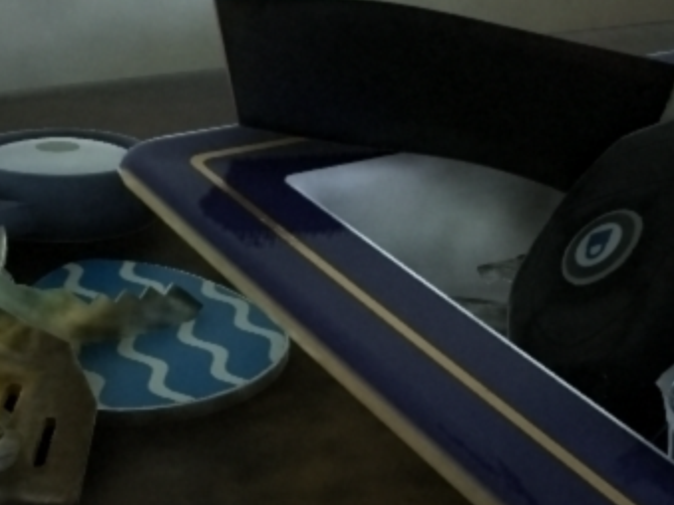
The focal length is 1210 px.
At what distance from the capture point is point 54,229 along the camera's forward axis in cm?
18.1

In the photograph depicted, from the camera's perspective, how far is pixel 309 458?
148mm

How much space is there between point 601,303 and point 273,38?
57mm

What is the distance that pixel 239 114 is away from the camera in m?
0.164

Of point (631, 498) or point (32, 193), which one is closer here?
point (631, 498)

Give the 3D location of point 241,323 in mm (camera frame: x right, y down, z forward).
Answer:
(-13, 10, 169)

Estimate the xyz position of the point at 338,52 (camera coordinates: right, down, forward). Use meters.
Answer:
(0.000, -0.027, 0.166)

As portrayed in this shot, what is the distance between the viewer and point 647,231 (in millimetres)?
141

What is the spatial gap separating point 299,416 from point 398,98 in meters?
0.046

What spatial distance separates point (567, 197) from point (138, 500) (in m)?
0.067

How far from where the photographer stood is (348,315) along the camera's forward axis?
0.127 m

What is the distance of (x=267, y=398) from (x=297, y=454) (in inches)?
0.49

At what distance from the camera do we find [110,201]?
7.23 inches

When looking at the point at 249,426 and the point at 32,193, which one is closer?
the point at 249,426

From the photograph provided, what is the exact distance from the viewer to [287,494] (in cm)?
14.1

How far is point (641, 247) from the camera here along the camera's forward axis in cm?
14.0

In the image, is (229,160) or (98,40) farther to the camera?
(98,40)

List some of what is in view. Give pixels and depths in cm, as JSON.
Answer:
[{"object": "strap", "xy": [422, 98], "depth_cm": 16.9}]
